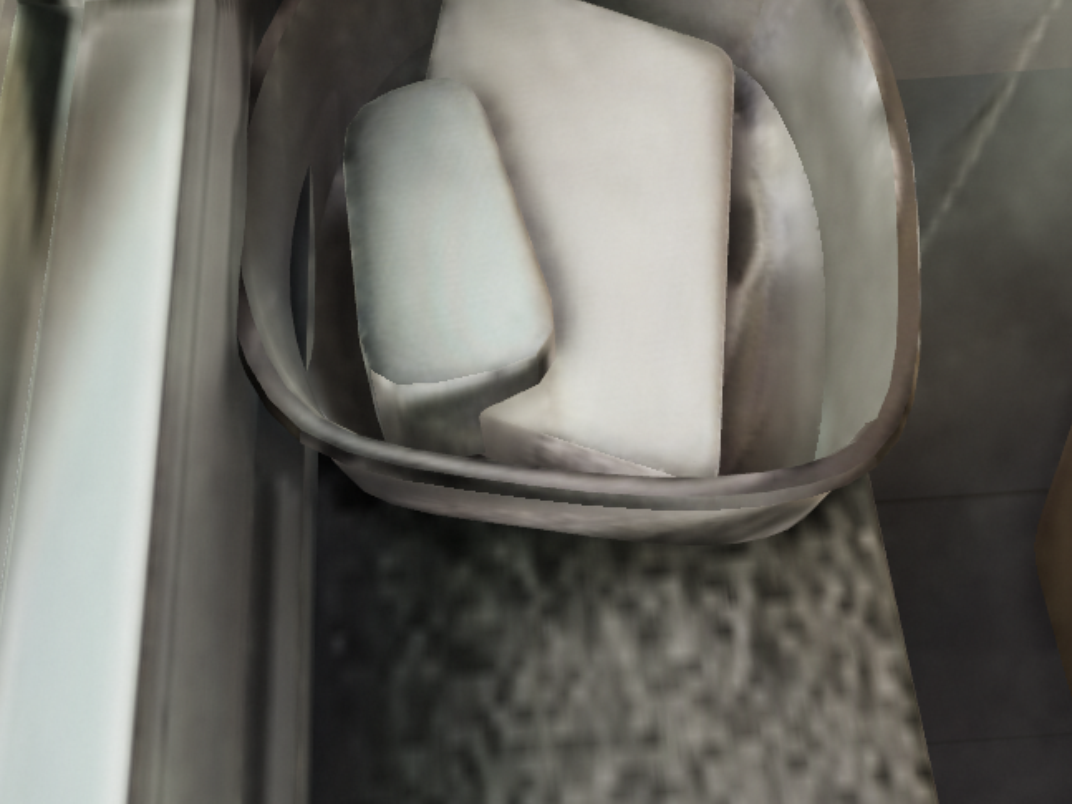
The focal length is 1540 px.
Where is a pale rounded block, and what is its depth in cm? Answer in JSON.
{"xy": [428, 383], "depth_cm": 18.3}
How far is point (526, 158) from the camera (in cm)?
21.0
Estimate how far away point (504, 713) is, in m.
0.183
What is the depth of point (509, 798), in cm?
17.7
